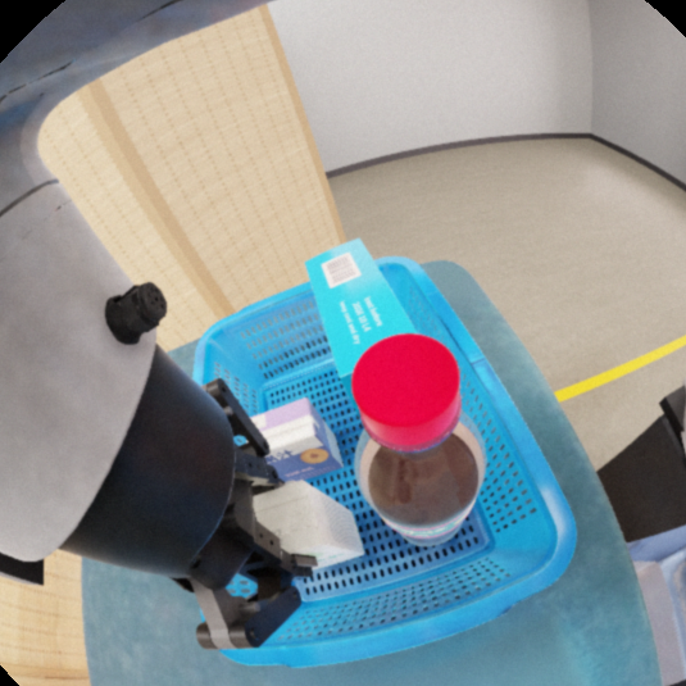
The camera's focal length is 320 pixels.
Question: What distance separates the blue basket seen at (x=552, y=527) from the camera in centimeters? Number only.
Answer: 14.7

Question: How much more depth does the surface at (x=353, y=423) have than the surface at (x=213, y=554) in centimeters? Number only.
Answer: 25.5

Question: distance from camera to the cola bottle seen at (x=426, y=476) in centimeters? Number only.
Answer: 10.2

